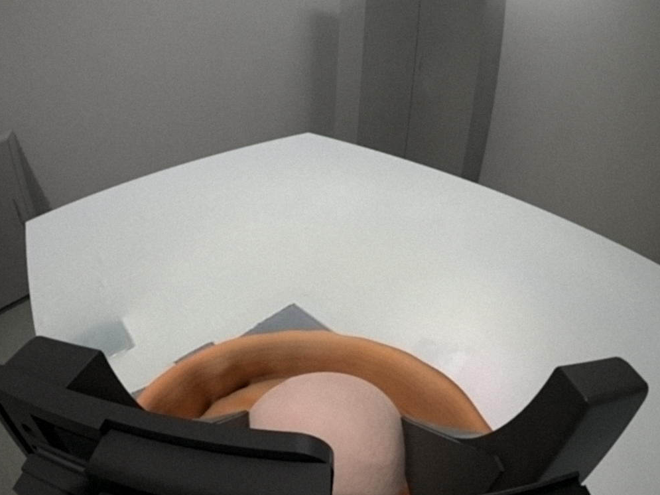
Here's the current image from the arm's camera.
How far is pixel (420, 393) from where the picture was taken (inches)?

Approximately 8.1 inches.

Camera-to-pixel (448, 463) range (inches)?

Approximately 3.2 inches.

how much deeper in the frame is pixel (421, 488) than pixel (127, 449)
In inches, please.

Approximately 2.7 inches.

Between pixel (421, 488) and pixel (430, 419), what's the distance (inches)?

Approximately 4.5 inches.

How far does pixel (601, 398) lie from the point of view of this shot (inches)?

Approximately 1.5 inches.

